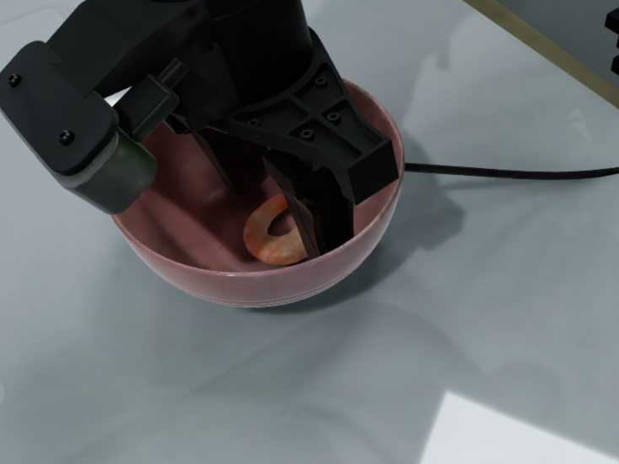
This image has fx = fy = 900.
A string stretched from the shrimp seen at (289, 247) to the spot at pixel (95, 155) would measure 13.9 cm.
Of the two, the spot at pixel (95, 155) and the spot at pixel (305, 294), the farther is the spot at pixel (305, 294).
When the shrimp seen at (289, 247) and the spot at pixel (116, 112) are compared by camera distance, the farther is the shrimp seen at (289, 247).
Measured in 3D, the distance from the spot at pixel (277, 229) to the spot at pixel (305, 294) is 6.6 cm.
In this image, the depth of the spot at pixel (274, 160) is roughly 34.3 cm.
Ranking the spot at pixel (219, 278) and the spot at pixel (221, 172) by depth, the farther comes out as the spot at pixel (221, 172).
